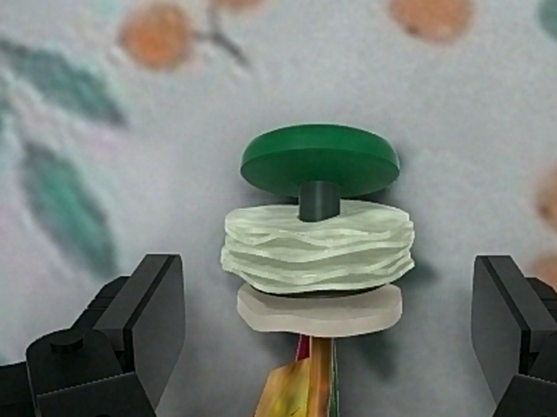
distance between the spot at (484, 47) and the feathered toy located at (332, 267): 92 mm.
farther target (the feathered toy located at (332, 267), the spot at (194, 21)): The spot at (194, 21).
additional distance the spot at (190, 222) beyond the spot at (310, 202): 27 mm.
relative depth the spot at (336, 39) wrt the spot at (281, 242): 49 mm.
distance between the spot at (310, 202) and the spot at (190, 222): 41 mm.
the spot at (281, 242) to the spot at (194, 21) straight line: 85 mm.
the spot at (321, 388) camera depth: 146 mm.
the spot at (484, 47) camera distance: 193 mm.
